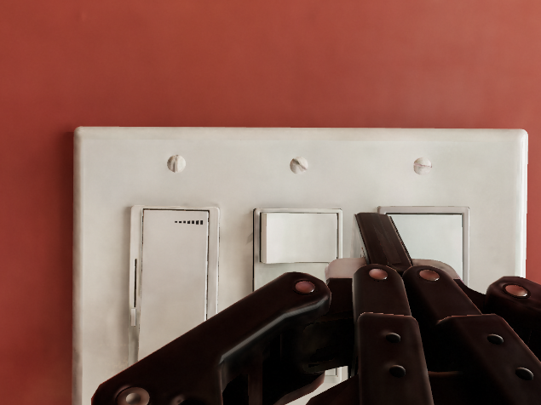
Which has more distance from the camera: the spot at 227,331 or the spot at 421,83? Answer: spot at 421,83
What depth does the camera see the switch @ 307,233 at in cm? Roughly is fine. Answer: 19
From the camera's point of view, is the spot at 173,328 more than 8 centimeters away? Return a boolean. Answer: true
